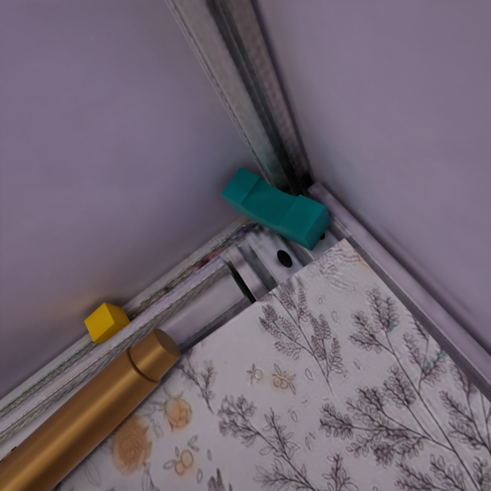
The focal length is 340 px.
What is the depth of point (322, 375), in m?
0.20
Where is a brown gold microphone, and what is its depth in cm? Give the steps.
Pixel: (80, 425)
Edges: (70, 397), (105, 437)
Size in pixels = sqrt((105 - 70)**2 + (437 - 397)**2) = 53 px
Real size ~ 3.2 cm
Distance = focal length * real size / size in pixels = 340 * 3.2 / 53 = 20.5 cm
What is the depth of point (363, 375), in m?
0.19
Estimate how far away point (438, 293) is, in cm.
20.5
